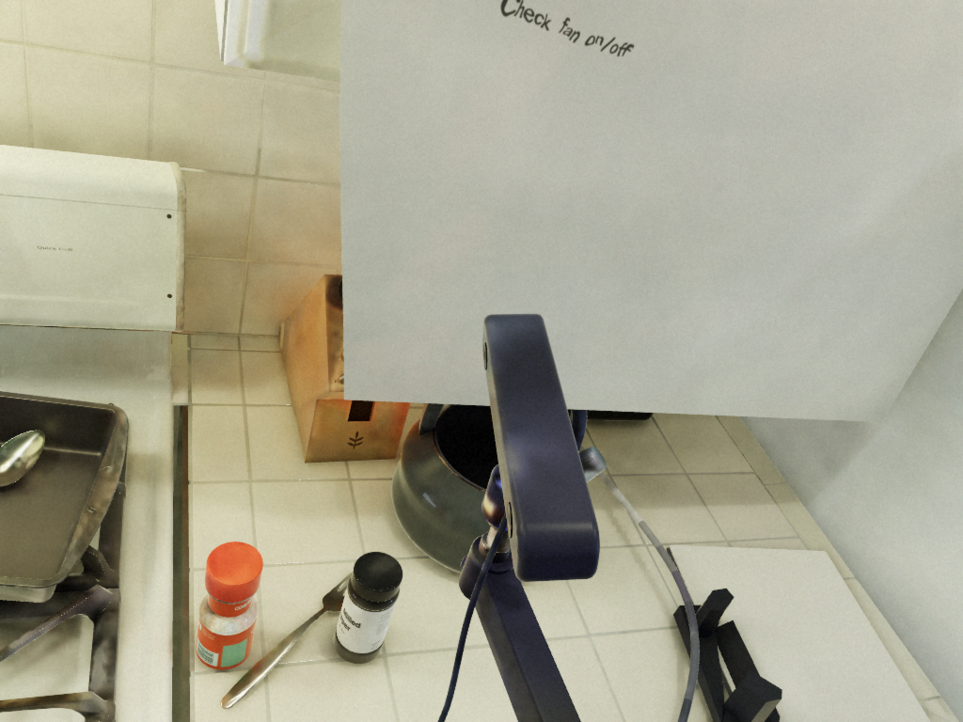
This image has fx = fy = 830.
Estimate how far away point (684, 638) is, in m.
0.844
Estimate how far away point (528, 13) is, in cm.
56.0
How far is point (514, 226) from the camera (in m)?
0.667
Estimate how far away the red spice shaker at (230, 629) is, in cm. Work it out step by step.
Actual size ≈ 4.7 cm
Endpoints: (197, 626), (254, 632)
Size in the image = sqrt((254 - 197)^2 + (632 - 626)^2) = 57 px
Distance = focal length * actual size / size in the image = 830 * 4.7 / 57 = 68.4 cm
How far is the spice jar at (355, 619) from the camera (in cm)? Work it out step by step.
Actual size ≈ 4.3 cm
Endpoints: (339, 615), (387, 629)
Size in the image = sqrt((387 - 339)^2 + (629 - 615)^2) = 50 px
Distance = focal length * actual size / size in the image = 830 * 4.3 / 50 = 71.4 cm
